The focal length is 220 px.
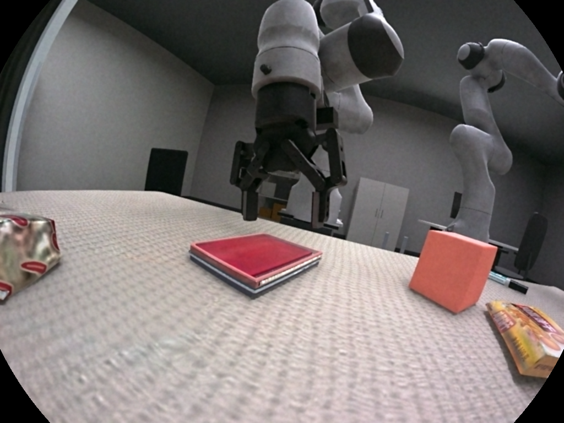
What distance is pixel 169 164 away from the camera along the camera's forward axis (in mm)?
1209

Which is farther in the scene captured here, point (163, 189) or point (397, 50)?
point (163, 189)

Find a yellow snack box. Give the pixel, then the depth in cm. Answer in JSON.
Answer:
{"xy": [504, 314], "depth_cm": 10.9}

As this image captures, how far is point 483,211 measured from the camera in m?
0.413

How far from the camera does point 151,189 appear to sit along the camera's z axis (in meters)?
1.268

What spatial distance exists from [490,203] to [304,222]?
54.9cm

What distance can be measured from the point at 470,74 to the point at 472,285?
2.611ft

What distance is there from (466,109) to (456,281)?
2.154ft

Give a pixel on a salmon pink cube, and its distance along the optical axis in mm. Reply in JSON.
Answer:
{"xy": [454, 261], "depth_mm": 164}

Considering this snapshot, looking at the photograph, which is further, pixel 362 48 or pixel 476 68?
pixel 476 68

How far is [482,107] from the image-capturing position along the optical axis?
40.5cm

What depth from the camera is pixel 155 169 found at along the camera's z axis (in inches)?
49.17

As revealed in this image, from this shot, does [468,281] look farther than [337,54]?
No

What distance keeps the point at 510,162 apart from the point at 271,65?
73.5cm

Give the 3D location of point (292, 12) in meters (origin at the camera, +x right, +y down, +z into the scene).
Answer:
(0.014, -0.261, 0.199)

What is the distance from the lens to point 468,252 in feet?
0.497

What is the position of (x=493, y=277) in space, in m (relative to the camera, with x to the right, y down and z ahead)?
(0.405, 0.127, 0.257)

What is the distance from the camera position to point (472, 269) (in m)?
0.143

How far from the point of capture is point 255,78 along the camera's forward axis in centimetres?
22.4
